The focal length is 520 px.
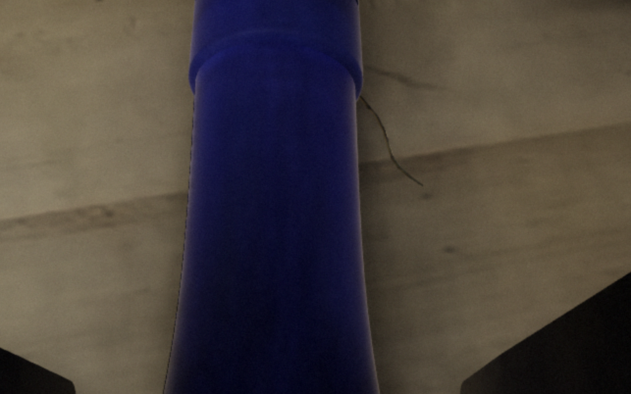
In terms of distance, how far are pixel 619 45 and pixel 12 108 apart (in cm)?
15.8

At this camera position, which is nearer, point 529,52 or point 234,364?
point 234,364

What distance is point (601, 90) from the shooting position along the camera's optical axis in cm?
13.6

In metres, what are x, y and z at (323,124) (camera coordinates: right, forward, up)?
(0.001, 0.092, 0.013)

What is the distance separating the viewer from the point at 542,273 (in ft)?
0.384

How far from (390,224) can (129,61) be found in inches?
3.12

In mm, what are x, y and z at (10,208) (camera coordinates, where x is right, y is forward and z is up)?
(-70, 120, -3)

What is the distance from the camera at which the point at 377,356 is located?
0.109 metres

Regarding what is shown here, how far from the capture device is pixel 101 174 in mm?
124

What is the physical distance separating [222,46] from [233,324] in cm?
5.2

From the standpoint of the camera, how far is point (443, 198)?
124mm

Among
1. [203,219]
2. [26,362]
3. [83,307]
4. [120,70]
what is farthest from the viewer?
[120,70]

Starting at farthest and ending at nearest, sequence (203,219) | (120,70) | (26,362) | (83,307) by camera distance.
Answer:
(120,70), (83,307), (203,219), (26,362)

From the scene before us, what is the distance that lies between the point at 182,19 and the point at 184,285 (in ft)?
0.281

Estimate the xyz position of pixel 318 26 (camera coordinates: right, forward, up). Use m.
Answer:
(0.001, 0.098, 0.031)

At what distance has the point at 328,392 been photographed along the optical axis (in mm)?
73

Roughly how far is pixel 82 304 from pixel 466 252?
0.085 metres

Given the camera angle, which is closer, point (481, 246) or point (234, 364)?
point (234, 364)

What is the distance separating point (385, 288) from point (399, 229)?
0.014 metres

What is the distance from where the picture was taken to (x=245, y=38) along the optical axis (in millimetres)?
96

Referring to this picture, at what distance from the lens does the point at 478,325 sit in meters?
0.112

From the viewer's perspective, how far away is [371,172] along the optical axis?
4.95 inches

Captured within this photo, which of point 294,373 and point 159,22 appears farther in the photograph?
point 159,22
